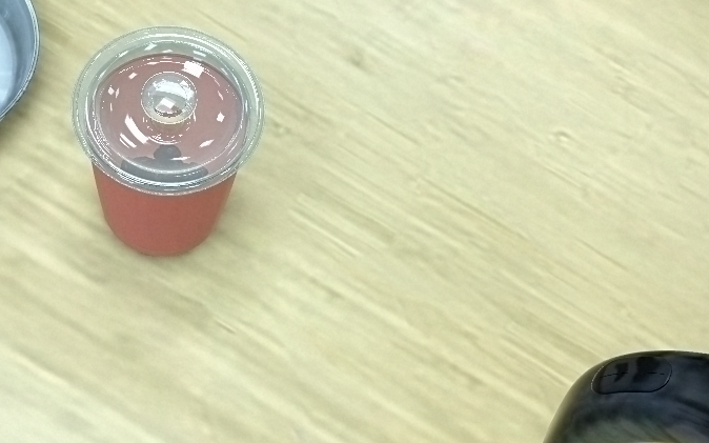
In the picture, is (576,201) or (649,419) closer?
(649,419)

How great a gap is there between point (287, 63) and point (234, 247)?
106mm

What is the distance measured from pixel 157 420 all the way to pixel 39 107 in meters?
0.177

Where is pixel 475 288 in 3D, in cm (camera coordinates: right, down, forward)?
(5.8, 3.2, 208.0)

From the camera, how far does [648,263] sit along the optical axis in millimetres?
2093

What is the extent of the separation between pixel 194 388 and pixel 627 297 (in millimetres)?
214

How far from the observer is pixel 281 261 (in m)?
2.080

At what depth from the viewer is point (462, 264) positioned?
208.6 centimetres

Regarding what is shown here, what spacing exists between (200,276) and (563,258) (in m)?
0.175

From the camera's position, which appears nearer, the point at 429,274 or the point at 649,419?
the point at 649,419

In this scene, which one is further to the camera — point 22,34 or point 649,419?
point 22,34

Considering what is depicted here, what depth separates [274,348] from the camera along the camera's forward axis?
2058 millimetres

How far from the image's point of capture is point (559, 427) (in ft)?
6.098

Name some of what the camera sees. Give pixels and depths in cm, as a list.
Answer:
- clear lid (171, 118): 199.0 cm

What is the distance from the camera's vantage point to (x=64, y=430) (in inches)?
79.94

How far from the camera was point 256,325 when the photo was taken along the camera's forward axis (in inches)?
81.22

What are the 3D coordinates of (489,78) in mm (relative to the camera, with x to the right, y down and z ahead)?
(66, -70, 2135)

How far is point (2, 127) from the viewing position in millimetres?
2104
